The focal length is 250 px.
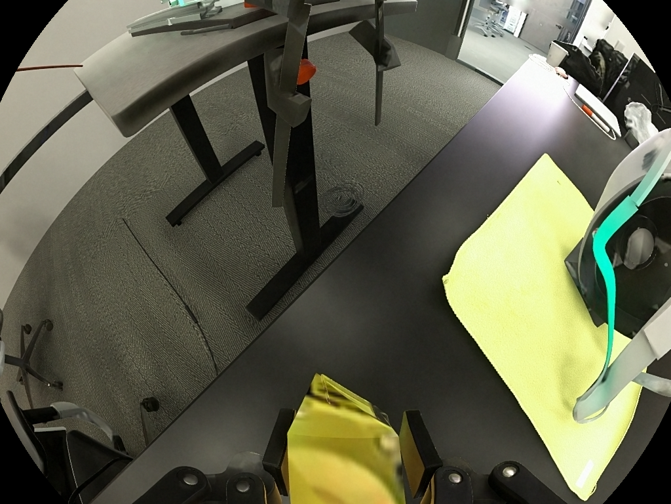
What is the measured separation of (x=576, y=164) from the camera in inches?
11.28

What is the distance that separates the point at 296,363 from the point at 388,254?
0.11m

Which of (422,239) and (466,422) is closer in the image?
(466,422)

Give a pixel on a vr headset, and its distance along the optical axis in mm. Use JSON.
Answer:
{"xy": [613, 249], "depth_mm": 136}

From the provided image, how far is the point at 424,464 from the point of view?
0.06 metres

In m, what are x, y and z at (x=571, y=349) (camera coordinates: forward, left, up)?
(0.163, -0.239, -0.099)

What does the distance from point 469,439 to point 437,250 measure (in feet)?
0.54

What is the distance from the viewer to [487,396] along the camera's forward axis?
6.19 inches

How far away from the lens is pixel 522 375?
0.16 m

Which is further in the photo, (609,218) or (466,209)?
(466,209)

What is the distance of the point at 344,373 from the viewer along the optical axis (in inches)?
6.64

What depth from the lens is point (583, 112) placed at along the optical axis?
40.8cm

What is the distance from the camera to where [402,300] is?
0.19 m

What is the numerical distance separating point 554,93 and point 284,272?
1076 mm

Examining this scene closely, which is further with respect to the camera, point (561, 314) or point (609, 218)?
point (561, 314)

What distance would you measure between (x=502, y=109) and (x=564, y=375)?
1.364 ft

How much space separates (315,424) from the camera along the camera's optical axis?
0.08 metres

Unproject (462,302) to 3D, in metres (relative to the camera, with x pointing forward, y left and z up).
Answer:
(0.187, -0.104, -0.041)
